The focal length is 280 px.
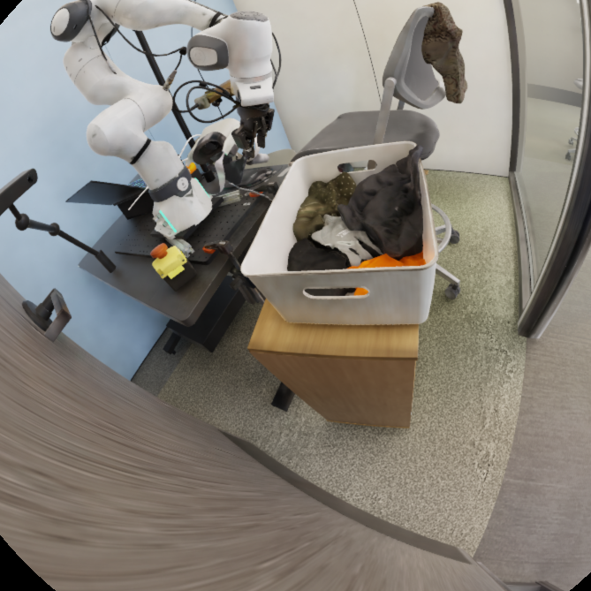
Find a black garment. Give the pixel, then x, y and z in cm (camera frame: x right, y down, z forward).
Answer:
(368,208), at (14.7, -17.4, 52.6)

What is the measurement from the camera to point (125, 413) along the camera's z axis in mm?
377

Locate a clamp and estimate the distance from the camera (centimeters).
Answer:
(250, 291), 70.4 centimeters

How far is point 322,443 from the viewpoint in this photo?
3.197ft

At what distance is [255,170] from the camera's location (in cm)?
89.7

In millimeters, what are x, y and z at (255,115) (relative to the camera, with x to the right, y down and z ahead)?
(-91, -383, 504)

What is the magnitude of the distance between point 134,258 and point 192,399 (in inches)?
31.66

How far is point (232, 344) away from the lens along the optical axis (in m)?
1.441

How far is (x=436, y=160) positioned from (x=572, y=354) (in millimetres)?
1678

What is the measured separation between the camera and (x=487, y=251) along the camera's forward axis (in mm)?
1231

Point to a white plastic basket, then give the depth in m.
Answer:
(402,302), 0.389 m

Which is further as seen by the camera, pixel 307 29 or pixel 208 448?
pixel 307 29

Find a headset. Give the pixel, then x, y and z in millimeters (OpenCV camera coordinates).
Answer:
(201,154), at (-310, -450, 784)

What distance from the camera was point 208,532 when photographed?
207 millimetres

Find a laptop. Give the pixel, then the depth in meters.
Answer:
[94, 189], 0.772 meters

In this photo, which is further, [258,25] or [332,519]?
[332,519]

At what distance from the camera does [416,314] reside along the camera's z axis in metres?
0.407

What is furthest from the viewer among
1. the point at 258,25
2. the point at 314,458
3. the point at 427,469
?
the point at 314,458

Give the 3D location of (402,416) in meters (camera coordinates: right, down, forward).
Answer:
(0.320, 0.375, 0.753)

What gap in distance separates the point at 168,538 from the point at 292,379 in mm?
494

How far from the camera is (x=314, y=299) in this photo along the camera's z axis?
0.436m

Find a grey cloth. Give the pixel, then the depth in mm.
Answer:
(337, 233), 553 mm

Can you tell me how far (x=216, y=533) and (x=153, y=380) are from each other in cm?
148.4
